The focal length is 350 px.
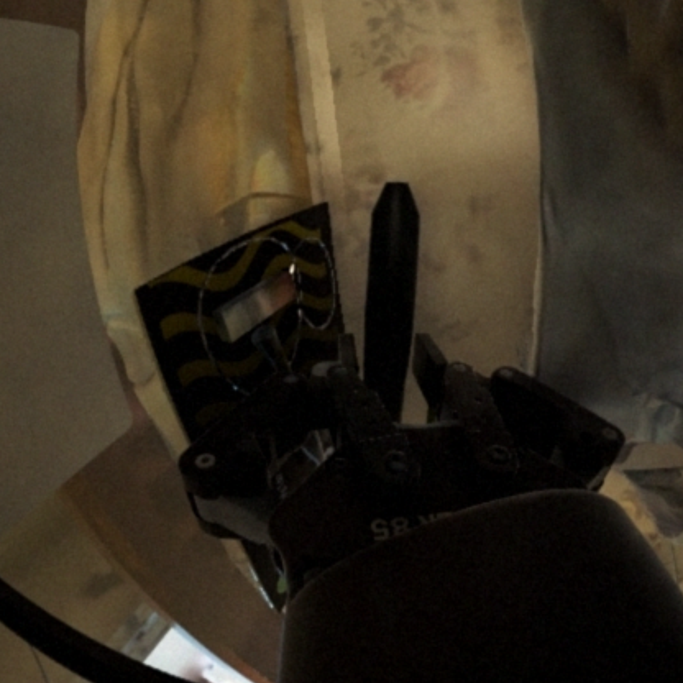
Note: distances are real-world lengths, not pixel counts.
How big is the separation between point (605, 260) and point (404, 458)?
8.2 centimetres

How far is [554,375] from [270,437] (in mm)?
101

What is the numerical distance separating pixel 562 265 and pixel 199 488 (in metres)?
0.121

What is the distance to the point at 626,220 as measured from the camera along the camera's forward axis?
7.4 centimetres

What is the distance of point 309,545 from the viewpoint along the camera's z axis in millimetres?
62

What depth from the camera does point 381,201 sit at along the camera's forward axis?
14.0 cm

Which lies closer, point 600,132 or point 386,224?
point 600,132

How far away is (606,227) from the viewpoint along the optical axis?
7.7 cm

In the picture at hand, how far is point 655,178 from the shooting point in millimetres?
64

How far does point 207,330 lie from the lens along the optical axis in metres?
0.111

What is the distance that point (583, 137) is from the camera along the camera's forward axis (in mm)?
70

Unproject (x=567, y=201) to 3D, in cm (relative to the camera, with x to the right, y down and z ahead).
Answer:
(6.8, -4.1, 8.2)

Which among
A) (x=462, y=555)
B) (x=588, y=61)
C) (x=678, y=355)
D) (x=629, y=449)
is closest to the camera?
(x=462, y=555)

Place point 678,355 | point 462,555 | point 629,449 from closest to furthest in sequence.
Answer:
point 462,555
point 678,355
point 629,449

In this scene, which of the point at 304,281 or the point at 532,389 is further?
the point at 304,281

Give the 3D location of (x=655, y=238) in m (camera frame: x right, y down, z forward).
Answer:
(0.096, -0.030, 0.071)

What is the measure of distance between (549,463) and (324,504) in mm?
63

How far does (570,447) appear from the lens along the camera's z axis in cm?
8.5

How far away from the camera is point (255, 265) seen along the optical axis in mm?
129

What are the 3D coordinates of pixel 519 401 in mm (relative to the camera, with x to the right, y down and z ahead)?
(72, 25, 127)

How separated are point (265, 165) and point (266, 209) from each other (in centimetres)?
2.1

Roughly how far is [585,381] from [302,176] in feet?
0.519

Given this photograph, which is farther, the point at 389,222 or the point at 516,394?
the point at 389,222
